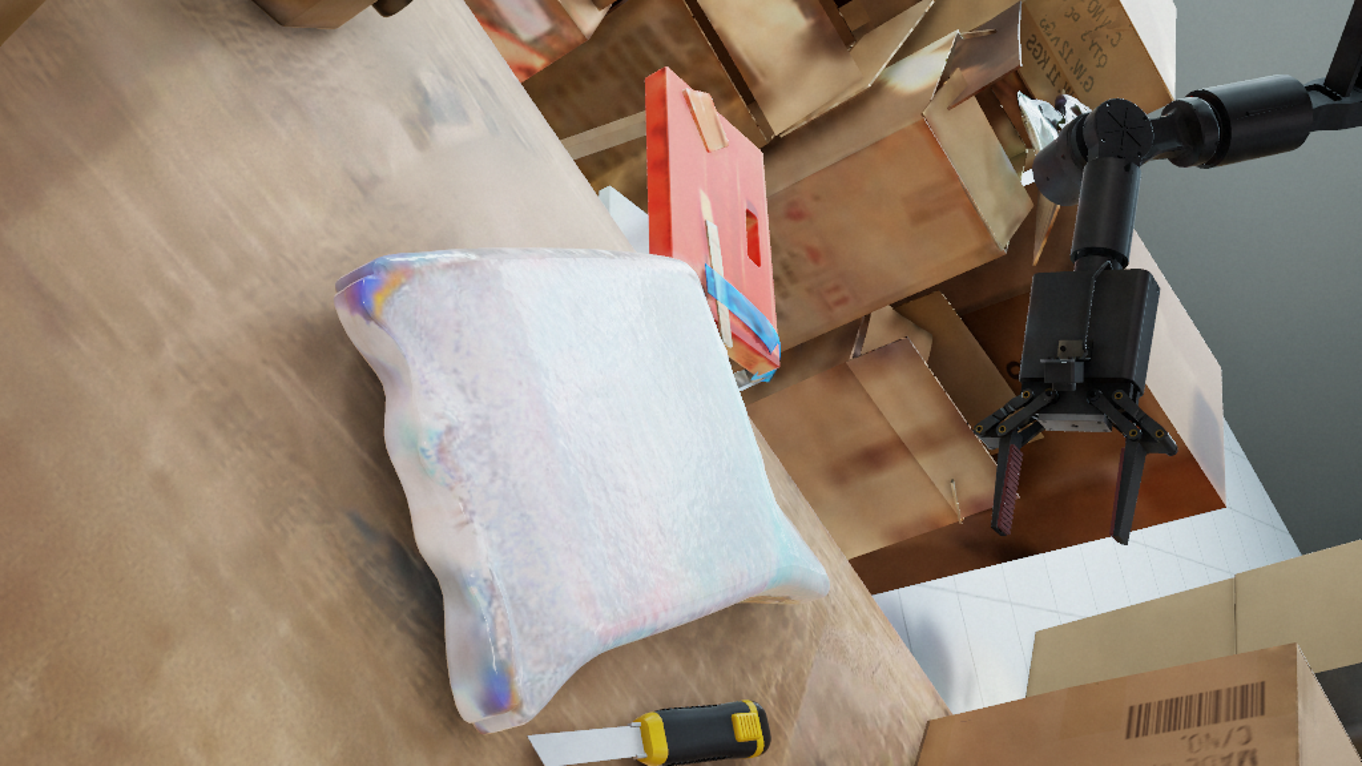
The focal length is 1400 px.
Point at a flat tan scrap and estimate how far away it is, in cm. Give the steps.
Position in the image: (708, 133)
Endpoints: (694, 90), (719, 148)
Apparent size = sqrt((719 - 694)^2 + (148 - 90)^2) = 63 px
Physical size: about 8.3 cm
Depth = focal length * physical size / apparent size = 1400 * 8.3 / 63 = 184.4 cm
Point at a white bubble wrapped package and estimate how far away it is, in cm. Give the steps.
Position in the image: (545, 541)
Endpoints: (476, 248), (640, 638)
Apparent size = sqrt((640 - 476)^2 + (638 - 248)^2) = 423 px
Physical size: about 23.4 cm
Depth = focal length * physical size / apparent size = 1400 * 23.4 / 423 = 77.4 cm
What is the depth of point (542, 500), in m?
0.745
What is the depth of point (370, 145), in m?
0.858
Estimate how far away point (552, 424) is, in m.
0.765
